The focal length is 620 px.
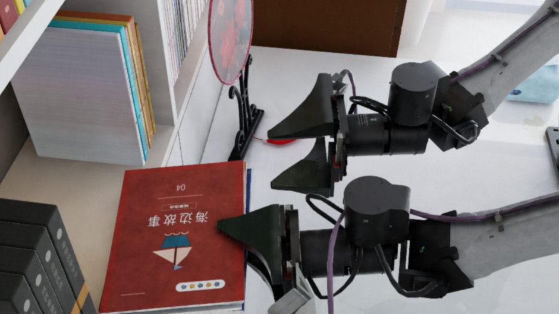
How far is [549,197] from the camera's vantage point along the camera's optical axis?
2.056 feet

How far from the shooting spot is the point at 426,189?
113.6cm

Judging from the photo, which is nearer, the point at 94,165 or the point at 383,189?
the point at 383,189

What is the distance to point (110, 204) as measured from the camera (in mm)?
851

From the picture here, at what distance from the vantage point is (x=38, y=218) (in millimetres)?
541

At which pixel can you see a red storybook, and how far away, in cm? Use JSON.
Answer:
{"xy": [176, 243], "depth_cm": 75.6}

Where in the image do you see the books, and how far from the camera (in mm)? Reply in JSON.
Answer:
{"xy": [94, 111], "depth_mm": 833}

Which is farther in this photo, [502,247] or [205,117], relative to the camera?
[205,117]

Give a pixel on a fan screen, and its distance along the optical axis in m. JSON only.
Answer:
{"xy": [235, 21], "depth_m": 1.053}

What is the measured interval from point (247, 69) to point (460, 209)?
0.459 metres

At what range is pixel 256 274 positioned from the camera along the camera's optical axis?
1.000 metres

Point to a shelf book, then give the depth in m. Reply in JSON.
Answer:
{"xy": [33, 216], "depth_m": 0.543}

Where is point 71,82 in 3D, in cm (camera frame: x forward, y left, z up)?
(80.1, 26.9, 9.6)

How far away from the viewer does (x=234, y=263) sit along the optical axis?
0.726 meters

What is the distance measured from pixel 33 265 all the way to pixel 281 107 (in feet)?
2.702

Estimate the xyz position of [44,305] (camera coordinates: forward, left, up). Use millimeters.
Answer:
(545, 207, -131)

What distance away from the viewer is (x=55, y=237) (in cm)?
55.5

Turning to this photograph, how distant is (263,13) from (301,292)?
856mm

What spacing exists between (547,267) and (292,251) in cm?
53.7

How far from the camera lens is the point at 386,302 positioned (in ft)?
3.177

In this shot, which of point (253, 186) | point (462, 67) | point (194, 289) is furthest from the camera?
point (462, 67)
